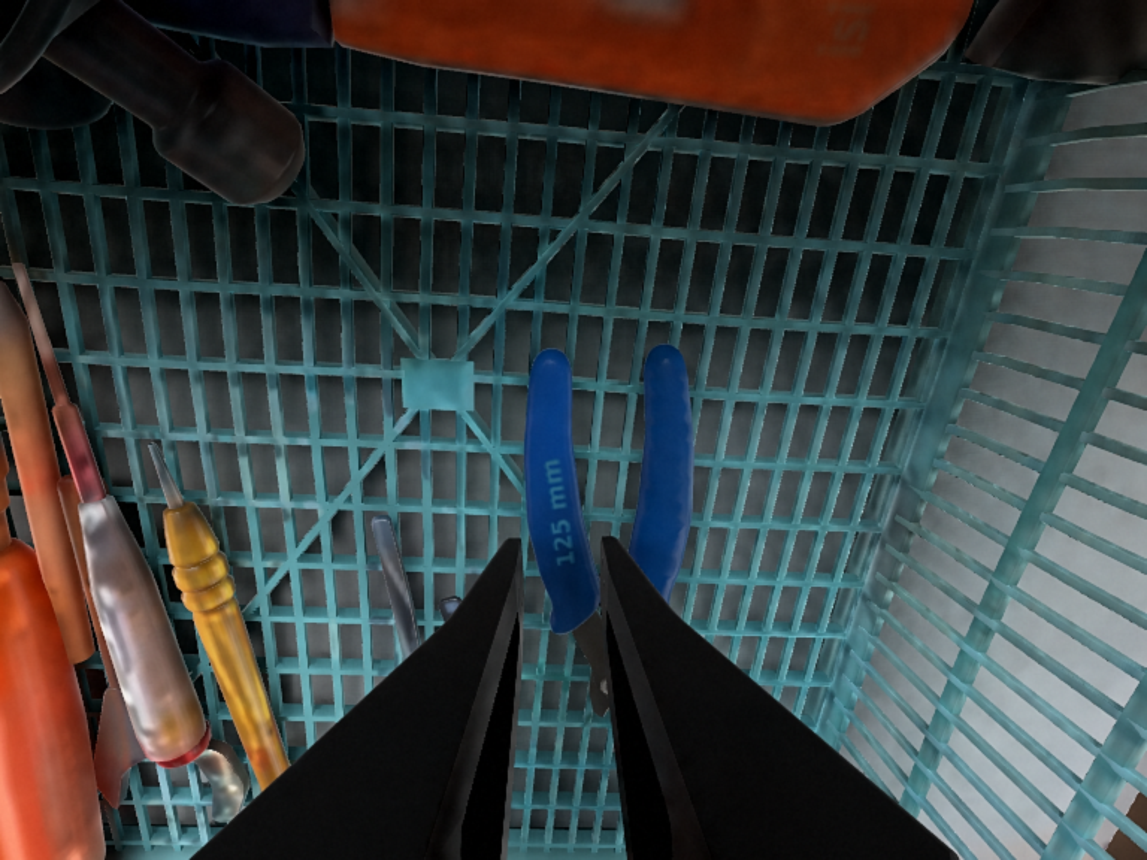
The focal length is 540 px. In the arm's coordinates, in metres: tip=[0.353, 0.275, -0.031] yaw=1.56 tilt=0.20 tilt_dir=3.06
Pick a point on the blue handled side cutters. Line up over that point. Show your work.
Blue handled side cutters: at (556, 542)
Where the gripper would land: (559, 507)
Offset right in the image ≈ -0.001 m
Offset up in the image ≈ -0.010 m
Image right, in the arm's axes = (cos(yaw), sin(yaw)) = (cos(1.56), sin(1.56)) = (0.011, 1.000)
Image up, in the arm's axes = (-sin(yaw), cos(yaw)) = (-1.000, 0.011)
Move = offset right × image right + offset up × image up = -0.001 × (0.011, 1.000) + (-0.010) × (-1.000, 0.011) = (0.010, -0.001) m
Goal = tip + move = (0.353, 0.275) + (0.010, -0.001) = (0.363, 0.274) m
Length of the move = √(0.010² + (-0.001)²) = 0.010 m
Already lined up (within 0.02 m)? 0.010 < 0.02, so yes
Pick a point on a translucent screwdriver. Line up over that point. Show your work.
Translucent screwdriver: at (151, 698)
Where the gripper would land: (559, 507)
Offset right in the image ≈ -0.110 m
Offset up in the image ≈ -0.051 m
Image right, in the arm's axes = (cos(yaw), sin(yaw)) = (cos(1.56), sin(1.56)) = (0.011, 1.000)
Image up, in the arm's axes = (-sin(yaw), cos(yaw)) = (-1.000, 0.011)
Move = offset right × image right + offset up × image up = -0.110 × (0.011, 1.000) + (-0.051) × (-1.000, 0.011) = (0.050, -0.111) m
Goal = tip + move = (0.353, 0.275) + (0.050, -0.111) = (0.403, 0.164) m
Length of the move = √(0.050² + (-0.111)²) = 0.122 m
Already lined up (within 0.02 m)? 0.122 ≥ 0.02, so no
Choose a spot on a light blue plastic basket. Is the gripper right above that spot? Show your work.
Light blue plastic basket: at (866, 575)
Where the gripper would land: (559, 507)
Offset right in the image ≈ 0.090 m
Offset up in the image ≈ -0.029 m
Image right, in the arm's axes = (cos(yaw), sin(yaw)) = (cos(1.56), sin(1.56)) = (0.011, 1.000)
Image up, in the arm's axes = (-sin(yaw), cos(yaw)) = (-1.000, 0.011)
Move = offset right × image right + offset up × image up = 0.090 × (0.011, 1.000) + (-0.029) × (-1.000, 0.011) = (0.030, 0.090) m
Goal = tip + move = (0.353, 0.275) + (0.030, 0.090) = (0.383, 0.365) m
Length of the move = √(0.030² + 0.090²) = 0.095 m
Lined up (within 0.02 m)? 0.095 ≥ 0.02, so no
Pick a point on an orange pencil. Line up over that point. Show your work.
Orange pencil: at (60, 580)
Where the gripper would land: (559, 507)
Offset right in the image ≈ -0.128 m
Offset up in the image ≈ -0.017 m
Image right, in the arm's axes = (cos(yaw), sin(yaw)) = (cos(1.56), sin(1.56)) = (0.011, 1.000)
Image up, in the arm's axes = (-sin(yaw), cos(yaw)) = (-1.000, 0.011)
Move = offset right × image right + offset up × image up = -0.128 × (0.011, 1.000) + (-0.017) × (-1.000, 0.011) = (0.016, -0.128) m
Goal = tip + move = (0.353, 0.275) + (0.016, -0.128) = (0.369, 0.147) m
Length of the move = √(0.016² + (-0.128)²) = 0.129 m
Already lined up (within 0.02 m)? 0.129 ≥ 0.02, so no
